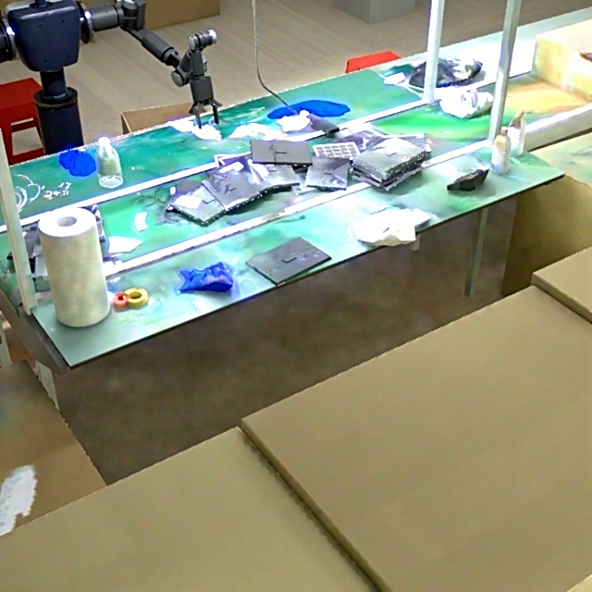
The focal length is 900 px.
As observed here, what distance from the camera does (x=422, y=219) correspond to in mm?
3142

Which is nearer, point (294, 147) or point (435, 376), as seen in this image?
point (435, 376)

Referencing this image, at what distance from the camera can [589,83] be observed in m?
3.94

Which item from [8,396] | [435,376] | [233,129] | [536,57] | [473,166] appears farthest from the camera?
[536,57]

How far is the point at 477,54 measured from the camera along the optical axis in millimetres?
4393

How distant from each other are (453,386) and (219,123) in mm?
2096

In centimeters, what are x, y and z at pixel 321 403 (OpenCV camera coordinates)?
(5.5, 23.5, 196.3)

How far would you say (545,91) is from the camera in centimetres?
405.4

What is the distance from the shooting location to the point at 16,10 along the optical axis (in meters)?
3.59

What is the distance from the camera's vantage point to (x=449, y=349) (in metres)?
2.11

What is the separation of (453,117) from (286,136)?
0.73m

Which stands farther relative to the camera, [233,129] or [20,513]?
[233,129]

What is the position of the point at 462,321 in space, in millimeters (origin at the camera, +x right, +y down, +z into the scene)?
(404, 62, 2195)

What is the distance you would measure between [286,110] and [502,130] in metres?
0.95

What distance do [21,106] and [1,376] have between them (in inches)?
92.40

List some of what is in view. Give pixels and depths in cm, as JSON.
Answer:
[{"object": "labelled panel", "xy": [199, 203], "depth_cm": 321.7}, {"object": "bottle", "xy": [498, 165], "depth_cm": 342.3}]

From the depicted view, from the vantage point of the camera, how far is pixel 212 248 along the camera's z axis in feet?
9.94

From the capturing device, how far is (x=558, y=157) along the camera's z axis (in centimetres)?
368.0
